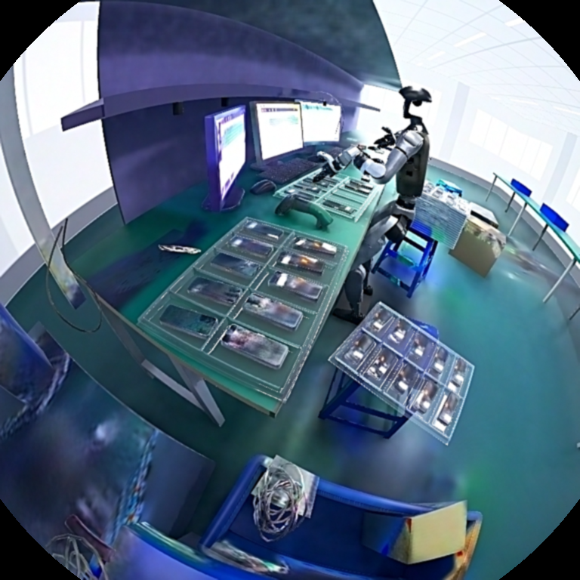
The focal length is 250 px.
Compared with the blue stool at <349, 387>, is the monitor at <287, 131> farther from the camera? yes
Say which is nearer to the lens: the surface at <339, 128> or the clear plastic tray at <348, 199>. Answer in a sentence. Comparing the surface at <339, 128> and the clear plastic tray at <348, 199>, the smaller distance from the camera belongs to the clear plastic tray at <348, 199>.
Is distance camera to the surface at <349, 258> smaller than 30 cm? no
